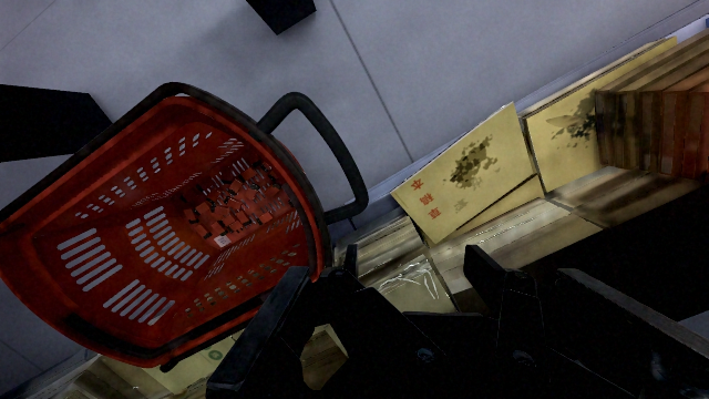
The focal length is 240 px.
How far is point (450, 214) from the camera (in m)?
0.506
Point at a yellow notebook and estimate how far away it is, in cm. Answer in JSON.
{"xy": [479, 175], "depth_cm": 47.7}
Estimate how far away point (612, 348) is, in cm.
8.4
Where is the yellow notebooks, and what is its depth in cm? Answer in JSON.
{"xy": [547, 126], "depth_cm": 44.4}
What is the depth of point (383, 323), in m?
0.076
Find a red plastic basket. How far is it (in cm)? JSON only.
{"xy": [61, 309], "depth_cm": 40.4}
